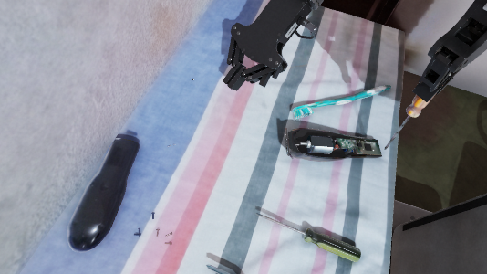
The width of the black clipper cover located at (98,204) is 45 millimeters.
